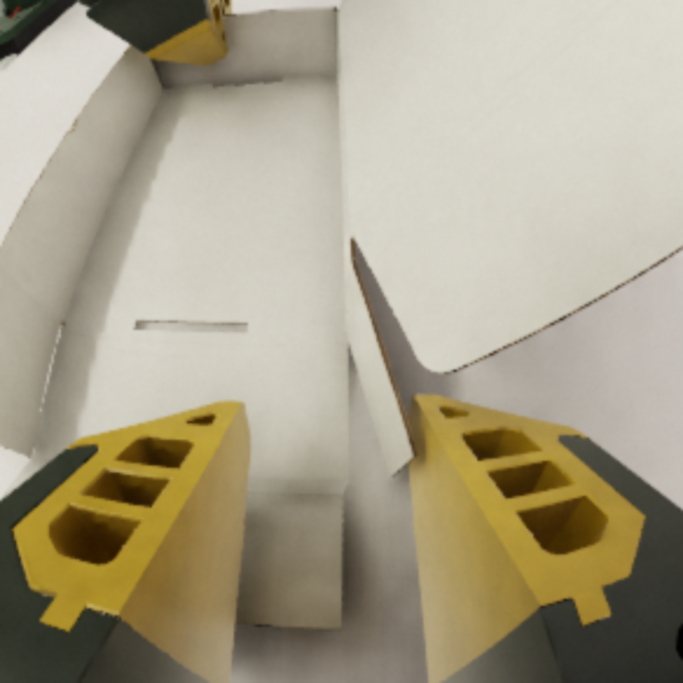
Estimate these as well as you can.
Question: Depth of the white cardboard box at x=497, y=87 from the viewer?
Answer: 0.06 m.

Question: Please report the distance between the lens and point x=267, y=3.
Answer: 0.25 m.

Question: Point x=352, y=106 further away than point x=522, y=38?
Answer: Yep.

